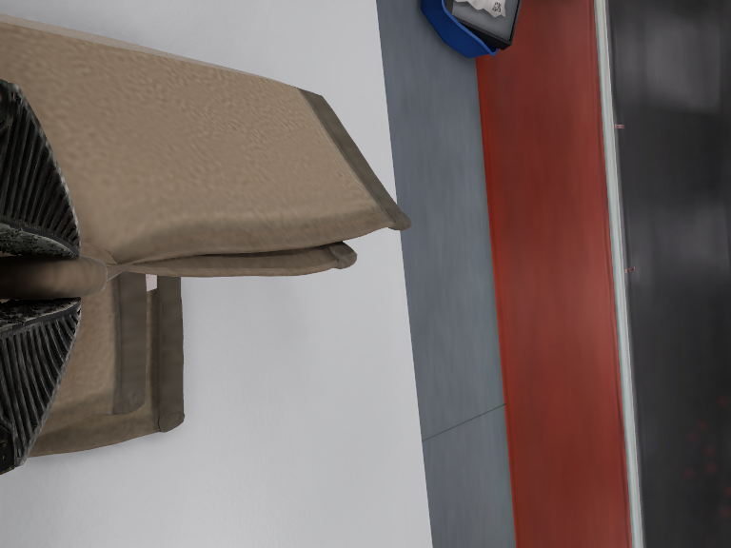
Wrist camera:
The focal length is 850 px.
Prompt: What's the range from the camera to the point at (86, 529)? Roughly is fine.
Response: 37 cm

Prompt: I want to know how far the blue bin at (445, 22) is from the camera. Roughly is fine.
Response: 202 cm

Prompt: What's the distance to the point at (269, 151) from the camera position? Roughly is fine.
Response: 30 cm

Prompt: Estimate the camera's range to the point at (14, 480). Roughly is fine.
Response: 34 cm

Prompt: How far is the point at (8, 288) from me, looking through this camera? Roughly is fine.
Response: 18 cm

